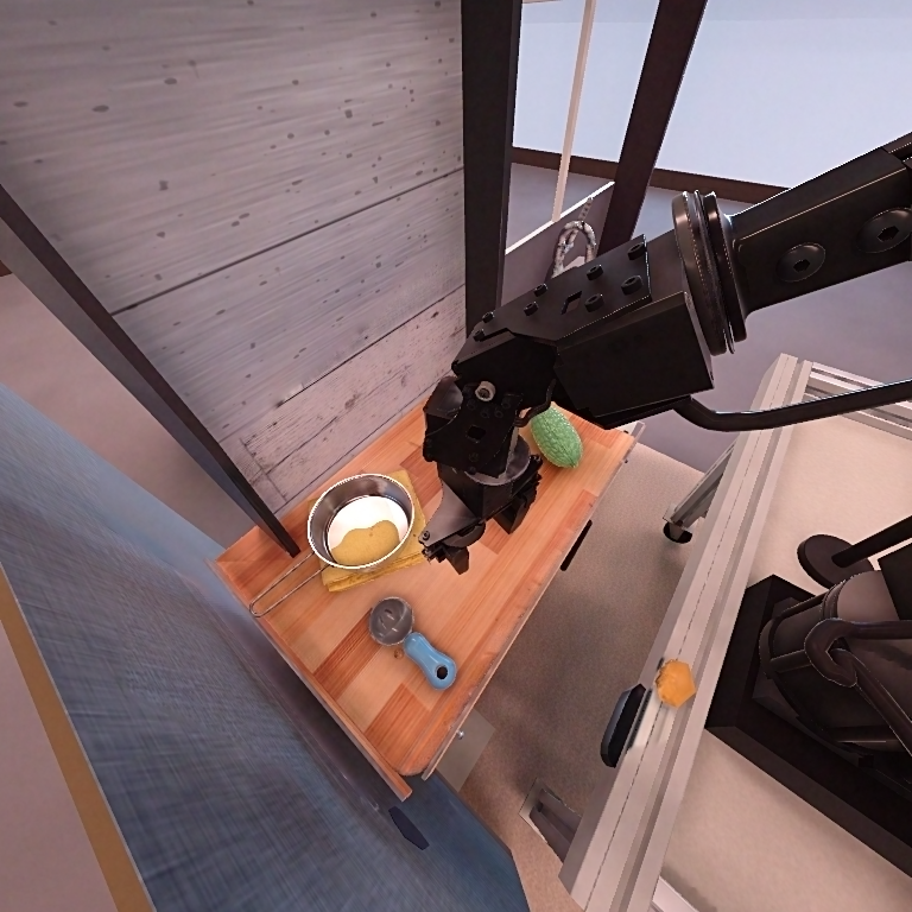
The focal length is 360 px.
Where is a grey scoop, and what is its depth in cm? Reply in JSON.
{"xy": [397, 622], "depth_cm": 30.5}
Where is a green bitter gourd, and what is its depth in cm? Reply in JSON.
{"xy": [565, 444], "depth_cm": 37.2}
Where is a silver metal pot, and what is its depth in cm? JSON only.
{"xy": [343, 508], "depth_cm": 37.2}
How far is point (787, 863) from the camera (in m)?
0.250
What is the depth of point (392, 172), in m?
0.285
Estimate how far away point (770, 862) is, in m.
0.251
